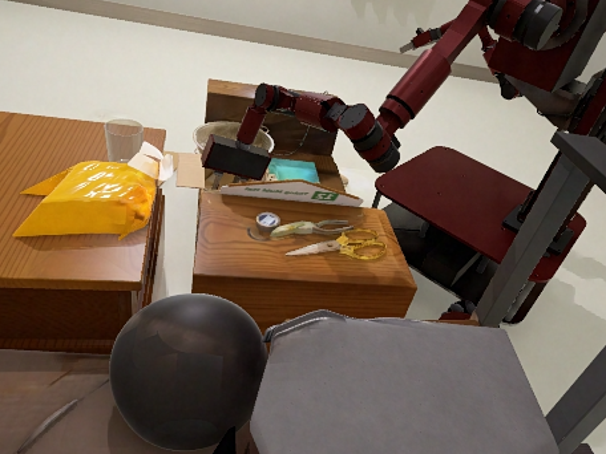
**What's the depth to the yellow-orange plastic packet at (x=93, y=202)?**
36 in.

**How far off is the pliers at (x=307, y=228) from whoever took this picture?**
41 in.

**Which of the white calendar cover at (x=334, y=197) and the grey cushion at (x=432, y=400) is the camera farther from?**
The white calendar cover.

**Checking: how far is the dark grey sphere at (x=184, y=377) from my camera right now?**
27 in.

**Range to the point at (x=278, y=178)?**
60 in.

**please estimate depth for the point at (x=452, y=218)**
57 in.

